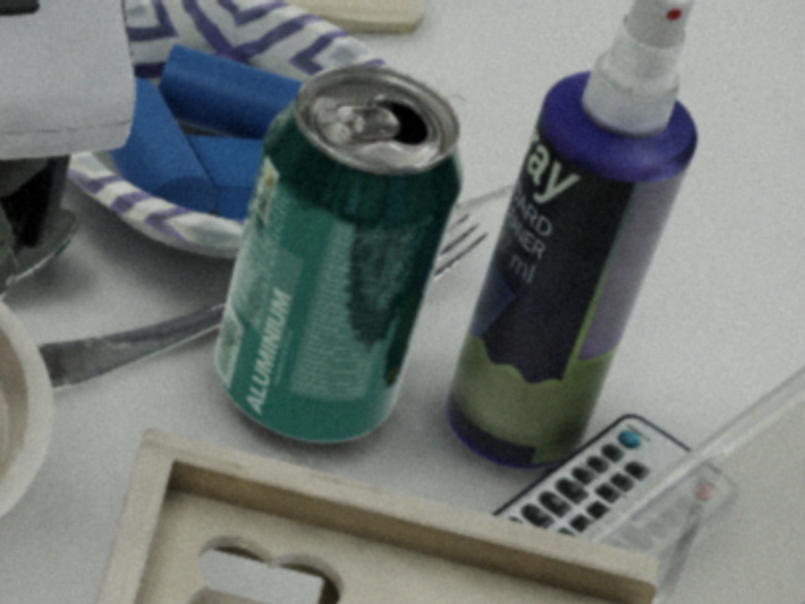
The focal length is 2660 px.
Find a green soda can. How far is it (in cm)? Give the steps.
Pixel: (316, 332)
Endpoints: (278, 433), (392, 69)
Span in pixels = sqrt((392 - 278)**2 + (433 - 69)**2) = 381 px
Real span ~ 12.9 cm
Distance = focal length * real span / span in pixels = 2660 * 12.9 / 381 = 90.1 cm
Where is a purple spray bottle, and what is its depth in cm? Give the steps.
Pixel: (531, 356)
Endpoints: (493, 250), (637, 298)
Span in pixels = sqrt((637 - 493)**2 + (298 - 250)**2) = 152 px
Real span ~ 5.0 cm
Distance = focal length * real span / span in pixels = 2660 * 5.0 / 152 = 87.5 cm
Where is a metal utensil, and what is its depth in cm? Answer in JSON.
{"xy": [77, 362], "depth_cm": 92.9}
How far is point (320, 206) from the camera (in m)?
0.846
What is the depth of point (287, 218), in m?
0.857
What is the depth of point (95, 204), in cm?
99.5
